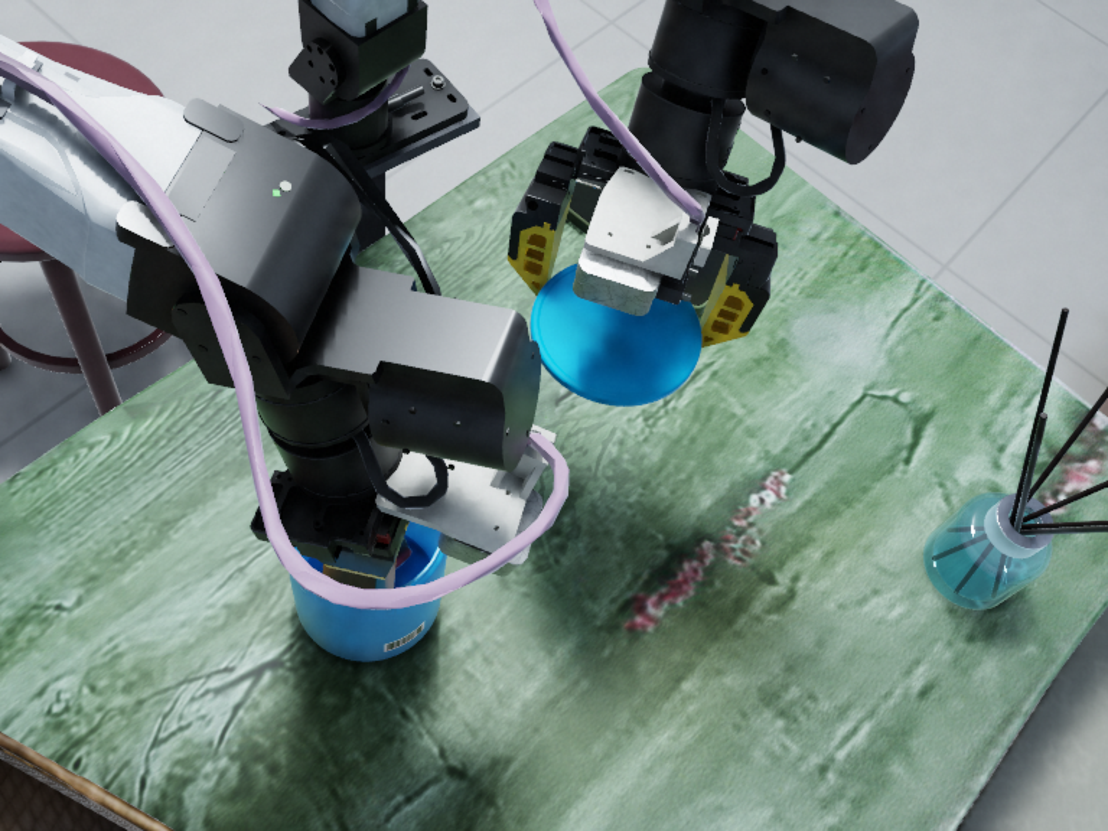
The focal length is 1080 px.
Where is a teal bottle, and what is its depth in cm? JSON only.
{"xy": [988, 574], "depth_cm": 72.3}
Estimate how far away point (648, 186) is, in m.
0.562
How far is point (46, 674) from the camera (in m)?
0.664
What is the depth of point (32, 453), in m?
1.525
